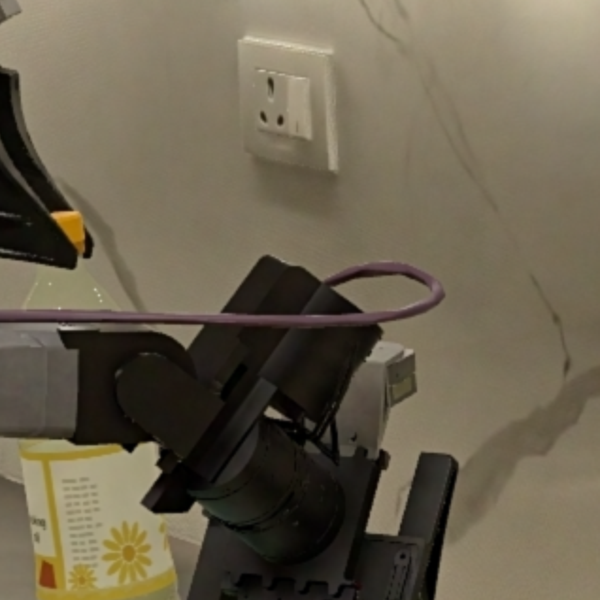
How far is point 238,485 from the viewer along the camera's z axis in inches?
83.34

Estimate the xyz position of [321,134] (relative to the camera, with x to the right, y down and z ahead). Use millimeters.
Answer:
(16, -119, 3030)

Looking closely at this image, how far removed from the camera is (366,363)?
87.18 inches

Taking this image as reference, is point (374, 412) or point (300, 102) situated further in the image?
point (300, 102)

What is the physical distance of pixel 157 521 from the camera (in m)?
2.498

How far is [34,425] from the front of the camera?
2.069 m

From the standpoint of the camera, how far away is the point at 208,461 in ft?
6.943

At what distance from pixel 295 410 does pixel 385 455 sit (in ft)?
0.309

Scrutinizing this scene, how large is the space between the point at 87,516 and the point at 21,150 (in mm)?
222

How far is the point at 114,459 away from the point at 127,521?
0.127ft

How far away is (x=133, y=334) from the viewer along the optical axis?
207.9 cm

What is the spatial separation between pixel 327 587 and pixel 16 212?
15.28 inches

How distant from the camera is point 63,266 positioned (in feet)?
8.097

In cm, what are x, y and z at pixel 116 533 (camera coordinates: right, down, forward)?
(-10.9, 13.8, 247.7)

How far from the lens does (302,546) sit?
7.155ft

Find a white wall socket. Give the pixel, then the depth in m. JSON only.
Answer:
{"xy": [276, 89], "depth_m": 3.071}
